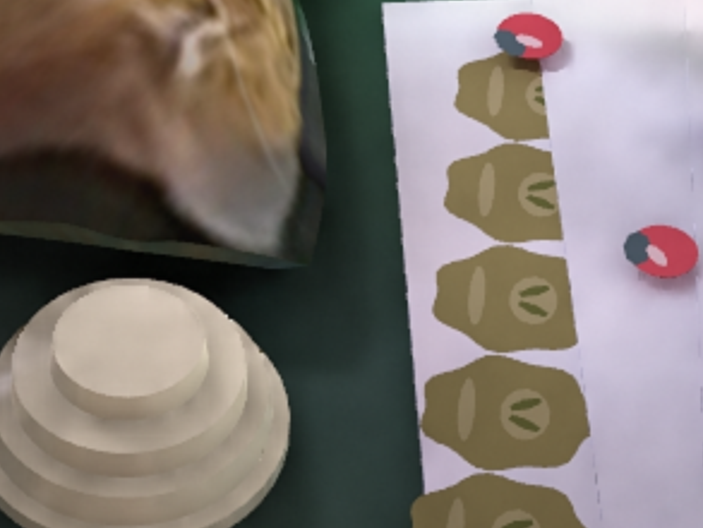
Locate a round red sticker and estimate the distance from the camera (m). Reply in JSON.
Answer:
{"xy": [533, 39], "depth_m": 0.775}

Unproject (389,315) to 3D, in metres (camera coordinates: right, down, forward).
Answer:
(0.009, 0.013, 0.715)

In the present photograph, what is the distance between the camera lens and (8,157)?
0.706m

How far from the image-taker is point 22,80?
0.708 metres

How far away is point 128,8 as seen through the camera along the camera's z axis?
70.3cm

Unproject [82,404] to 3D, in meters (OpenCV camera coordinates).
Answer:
(-0.060, 0.031, 0.656)

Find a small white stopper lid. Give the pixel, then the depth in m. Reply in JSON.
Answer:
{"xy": [123, 404], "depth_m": 0.653}

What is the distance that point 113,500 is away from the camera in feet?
2.146

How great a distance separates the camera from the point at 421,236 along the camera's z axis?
0.730 m

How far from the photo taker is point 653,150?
29.62 inches

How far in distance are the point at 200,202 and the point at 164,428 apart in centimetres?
6.9

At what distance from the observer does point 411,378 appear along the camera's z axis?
701mm

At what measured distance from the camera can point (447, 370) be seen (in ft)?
2.296
